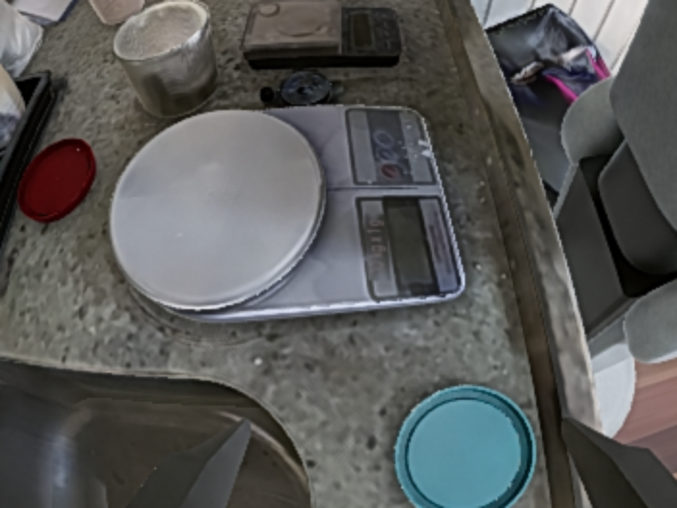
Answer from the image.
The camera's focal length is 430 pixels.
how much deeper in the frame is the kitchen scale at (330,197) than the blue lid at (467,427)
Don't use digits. Five centimetres.
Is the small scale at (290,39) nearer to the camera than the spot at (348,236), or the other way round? The spot at (348,236).
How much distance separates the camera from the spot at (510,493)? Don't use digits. Twenty-one centimetres.
